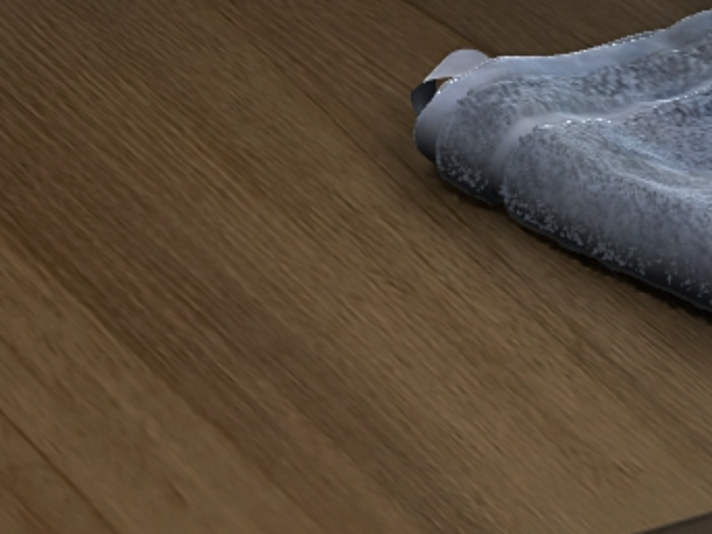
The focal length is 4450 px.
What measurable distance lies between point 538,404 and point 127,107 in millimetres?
206

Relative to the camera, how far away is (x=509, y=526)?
111.7 cm

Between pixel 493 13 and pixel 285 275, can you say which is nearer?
pixel 285 275

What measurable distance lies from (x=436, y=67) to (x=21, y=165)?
0.127 metres

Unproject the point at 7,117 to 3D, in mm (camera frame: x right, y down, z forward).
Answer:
(-103, -44, 1313)

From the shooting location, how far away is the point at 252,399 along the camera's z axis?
1.169 metres

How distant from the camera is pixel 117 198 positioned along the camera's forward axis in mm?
1269

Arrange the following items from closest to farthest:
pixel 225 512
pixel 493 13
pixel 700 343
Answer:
pixel 225 512
pixel 700 343
pixel 493 13

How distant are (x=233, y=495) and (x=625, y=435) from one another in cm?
10.8

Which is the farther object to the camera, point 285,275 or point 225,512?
point 285,275

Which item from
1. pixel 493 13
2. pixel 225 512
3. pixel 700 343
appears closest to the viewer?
pixel 225 512

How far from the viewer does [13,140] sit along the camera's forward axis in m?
1.299

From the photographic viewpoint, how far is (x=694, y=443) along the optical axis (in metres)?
1.158

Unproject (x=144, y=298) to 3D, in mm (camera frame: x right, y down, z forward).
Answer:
(-58, 9, 1217)

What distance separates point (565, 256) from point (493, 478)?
12.6 cm

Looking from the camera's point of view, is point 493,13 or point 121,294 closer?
point 121,294

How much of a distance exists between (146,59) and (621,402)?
0.242m

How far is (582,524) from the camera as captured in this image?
1.119 metres

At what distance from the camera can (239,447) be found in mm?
1147

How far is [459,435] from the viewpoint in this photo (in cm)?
115.7

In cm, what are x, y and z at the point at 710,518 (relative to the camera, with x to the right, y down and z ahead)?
(9.0, 6.4, 112.8)

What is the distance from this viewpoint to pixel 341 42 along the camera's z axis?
1.368 m

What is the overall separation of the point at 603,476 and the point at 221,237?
0.529 ft
